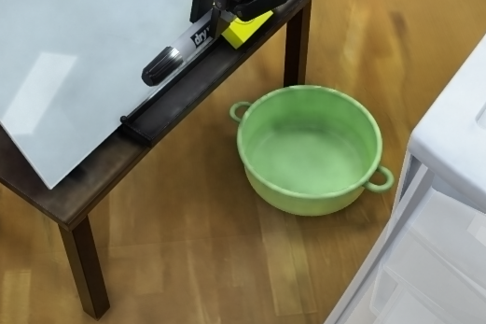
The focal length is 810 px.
Looking at this photo, what's the depth of the green bowl (cm)? -> 91.9 centimeters
Measure the width of the green bowl from the image. (in cm) -> 15.6 centimeters
